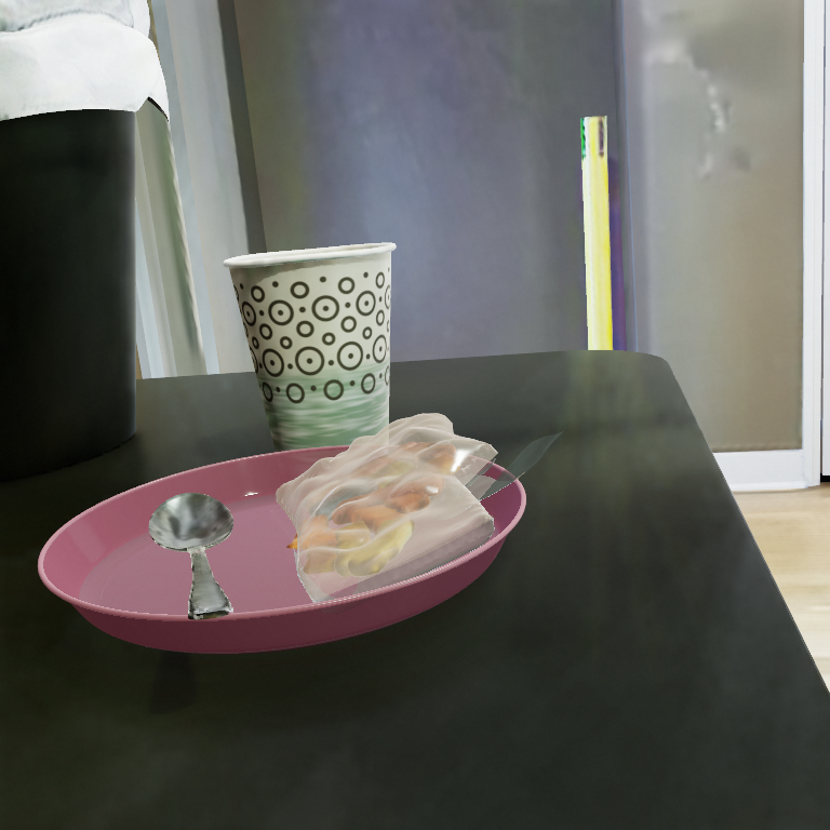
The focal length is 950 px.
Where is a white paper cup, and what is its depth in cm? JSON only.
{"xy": [345, 387], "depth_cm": 47.4}
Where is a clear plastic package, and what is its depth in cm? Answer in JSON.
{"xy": [340, 538], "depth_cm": 33.6}
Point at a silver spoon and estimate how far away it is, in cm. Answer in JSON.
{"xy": [176, 526], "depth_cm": 41.5}
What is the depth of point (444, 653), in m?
0.30
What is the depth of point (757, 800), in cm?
21.5
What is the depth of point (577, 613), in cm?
31.4
